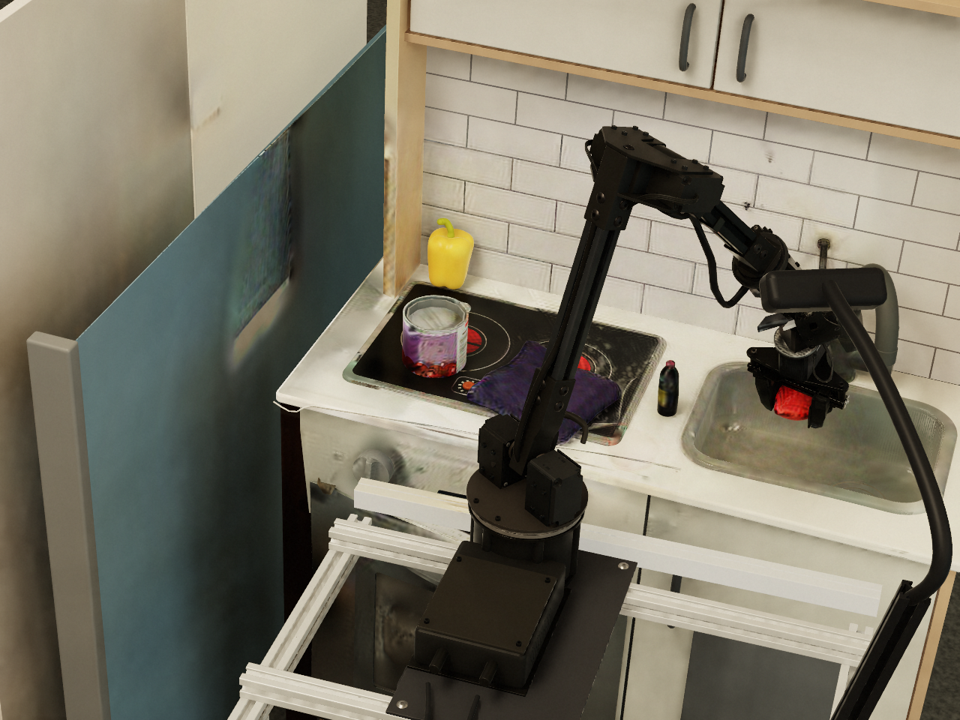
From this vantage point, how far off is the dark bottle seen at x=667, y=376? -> about 1.76 m
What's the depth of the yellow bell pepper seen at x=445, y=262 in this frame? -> about 1.93 m
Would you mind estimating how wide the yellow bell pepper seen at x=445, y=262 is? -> about 0.05 m
